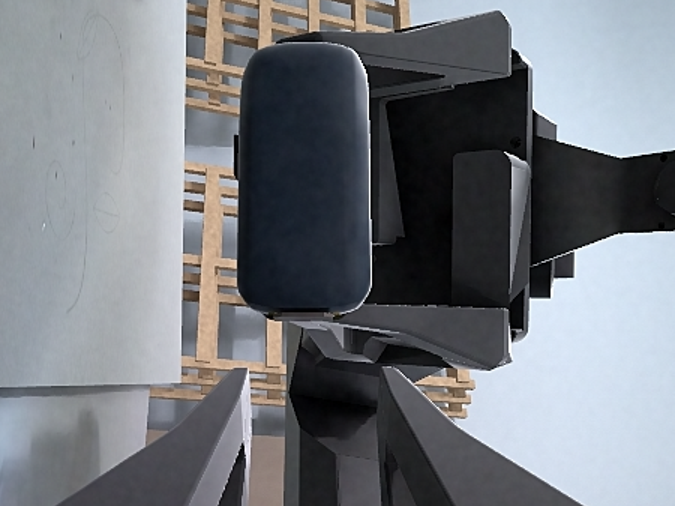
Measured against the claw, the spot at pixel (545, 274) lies right.
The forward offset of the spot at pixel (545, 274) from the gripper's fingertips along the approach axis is 6in.
